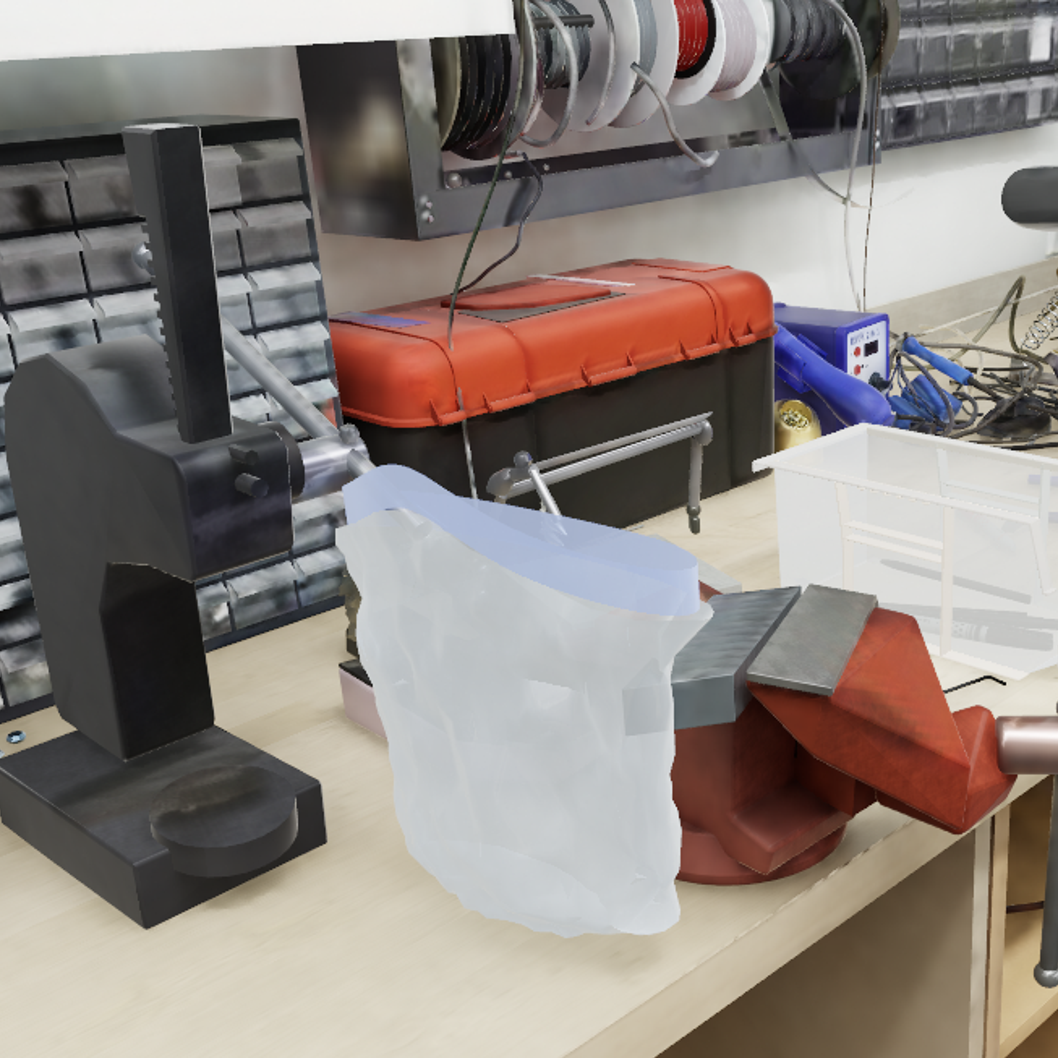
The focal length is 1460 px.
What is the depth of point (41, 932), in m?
0.82
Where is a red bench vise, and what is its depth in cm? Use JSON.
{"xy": [752, 707], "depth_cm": 79.7}
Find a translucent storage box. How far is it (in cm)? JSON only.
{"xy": [861, 507], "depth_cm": 112.5}
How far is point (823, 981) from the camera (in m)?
1.18
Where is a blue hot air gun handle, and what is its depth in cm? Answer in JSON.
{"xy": [851, 389], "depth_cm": 152.7}
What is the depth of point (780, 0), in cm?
148.0
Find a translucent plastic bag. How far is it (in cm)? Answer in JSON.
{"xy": [559, 736], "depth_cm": 70.2}
